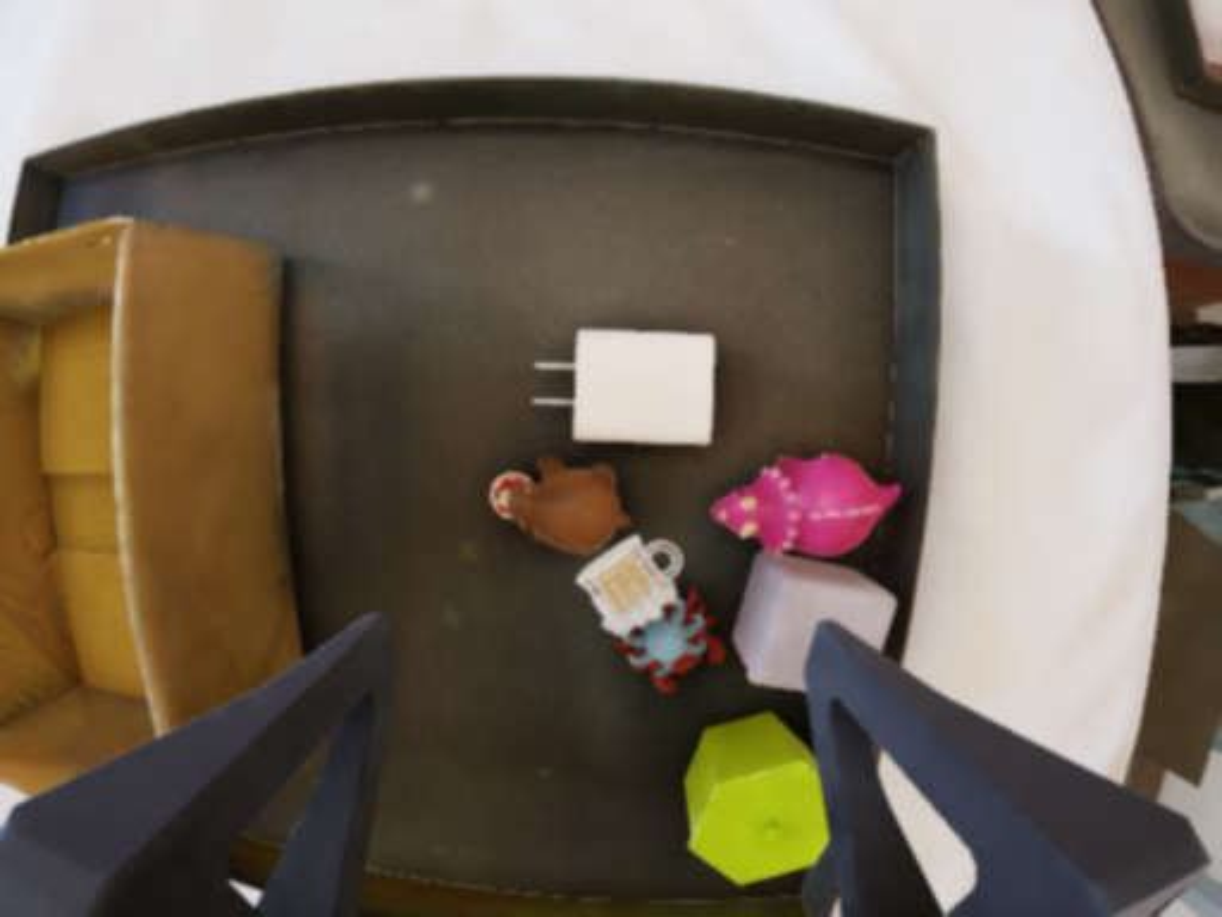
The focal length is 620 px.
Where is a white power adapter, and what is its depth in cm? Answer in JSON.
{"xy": [607, 383], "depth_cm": 19.5}
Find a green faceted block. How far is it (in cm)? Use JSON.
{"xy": [745, 746], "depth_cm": 20.1}
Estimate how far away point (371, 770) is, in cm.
9.3
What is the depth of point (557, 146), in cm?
20.5
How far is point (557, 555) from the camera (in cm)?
21.7
